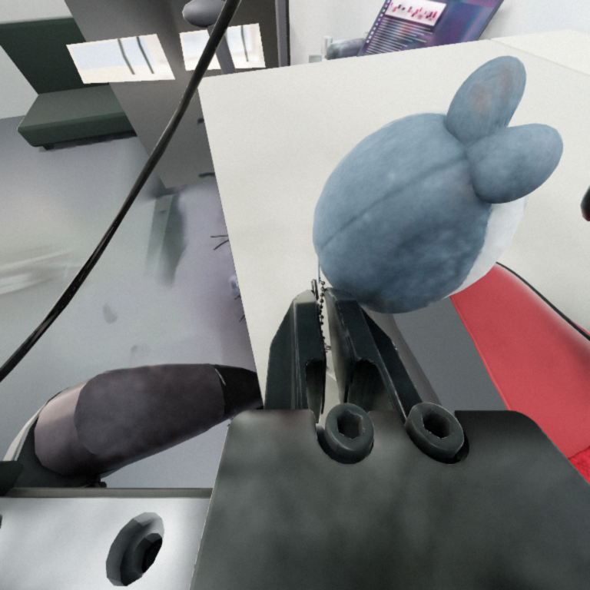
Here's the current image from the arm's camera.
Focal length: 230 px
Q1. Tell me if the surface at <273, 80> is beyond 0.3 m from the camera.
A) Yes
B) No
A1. A) Yes

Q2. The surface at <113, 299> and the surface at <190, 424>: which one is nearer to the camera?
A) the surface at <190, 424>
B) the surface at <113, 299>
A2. A) the surface at <190, 424>

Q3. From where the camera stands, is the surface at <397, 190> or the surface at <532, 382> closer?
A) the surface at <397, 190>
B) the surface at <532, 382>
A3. A) the surface at <397, 190>

